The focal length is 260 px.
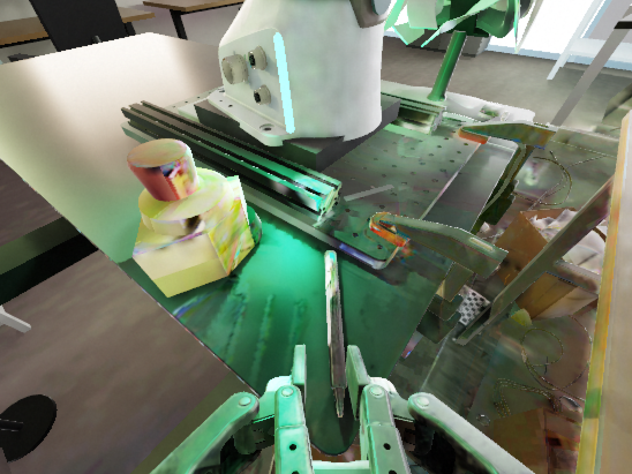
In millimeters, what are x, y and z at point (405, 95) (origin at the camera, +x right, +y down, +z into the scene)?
(159, -248, 513)

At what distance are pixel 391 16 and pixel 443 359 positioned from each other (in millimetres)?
1098

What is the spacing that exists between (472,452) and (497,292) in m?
1.452

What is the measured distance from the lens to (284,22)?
9.25 inches

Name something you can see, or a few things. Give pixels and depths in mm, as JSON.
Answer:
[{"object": "long thin rod", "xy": [339, 378], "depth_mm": 150}, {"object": "yellow container", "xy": [216, 230], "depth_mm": 192}]

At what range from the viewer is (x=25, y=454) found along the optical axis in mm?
761

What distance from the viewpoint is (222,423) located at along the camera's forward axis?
8.8 centimetres

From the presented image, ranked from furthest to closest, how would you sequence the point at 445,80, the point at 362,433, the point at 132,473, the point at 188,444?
the point at 132,473 > the point at 445,80 > the point at 362,433 > the point at 188,444

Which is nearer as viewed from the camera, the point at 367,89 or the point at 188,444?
the point at 188,444

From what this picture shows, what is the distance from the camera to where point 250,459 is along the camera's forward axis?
0.311ft

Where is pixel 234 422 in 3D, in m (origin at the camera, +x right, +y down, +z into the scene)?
(-0.032, 0.073, 0.089)

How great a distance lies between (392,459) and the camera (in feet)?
0.237

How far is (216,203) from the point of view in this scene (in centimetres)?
19.0

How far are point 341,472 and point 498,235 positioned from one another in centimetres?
179.7

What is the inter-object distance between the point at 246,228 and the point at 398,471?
0.643ft

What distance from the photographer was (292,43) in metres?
0.238

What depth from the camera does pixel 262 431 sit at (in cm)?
9.7

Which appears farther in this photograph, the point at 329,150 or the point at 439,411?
the point at 329,150
